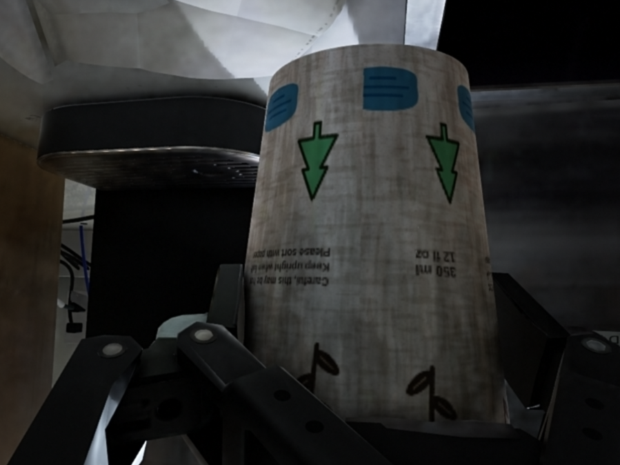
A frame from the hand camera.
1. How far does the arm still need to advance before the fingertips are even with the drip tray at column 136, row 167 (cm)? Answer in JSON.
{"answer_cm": 24.6}
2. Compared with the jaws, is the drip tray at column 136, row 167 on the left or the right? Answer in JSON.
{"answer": "left"}
